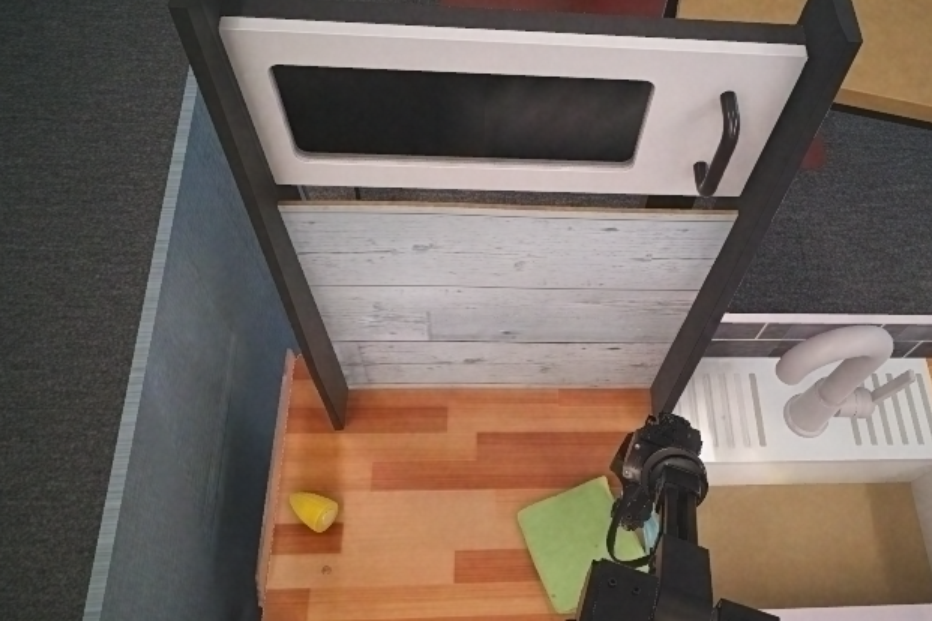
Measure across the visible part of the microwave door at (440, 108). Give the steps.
Actual size: about 31.7 cm
Edge pixels: (244, 99), (774, 126)
Size in pixels = sqrt((774 - 244)^2 + (126 - 99)^2) = 531 px
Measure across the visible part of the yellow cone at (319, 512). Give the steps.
Actual size: about 4.3 cm
Edge pixels: (299, 492), (331, 524)
Size in pixels = sqrt((331 - 299)^2 + (524 - 492)^2) = 45 px
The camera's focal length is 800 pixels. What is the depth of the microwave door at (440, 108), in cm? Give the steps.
Depth = focal length * actual size / size in pixels = 800 * 31.7 / 531 = 47.8 cm
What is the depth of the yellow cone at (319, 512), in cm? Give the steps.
Depth = focal length * actual size / size in pixels = 800 * 4.3 / 45 = 76.4 cm
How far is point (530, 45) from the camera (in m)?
0.432
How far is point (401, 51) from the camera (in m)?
0.432
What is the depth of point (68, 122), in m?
1.575
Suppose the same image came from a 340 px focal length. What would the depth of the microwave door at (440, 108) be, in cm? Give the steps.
Depth = focal length * actual size / size in pixels = 340 * 31.7 / 531 = 20.3 cm
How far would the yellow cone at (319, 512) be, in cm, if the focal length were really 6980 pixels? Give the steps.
Depth = focal length * actual size / size in pixels = 6980 * 4.3 / 45 = 667.0 cm
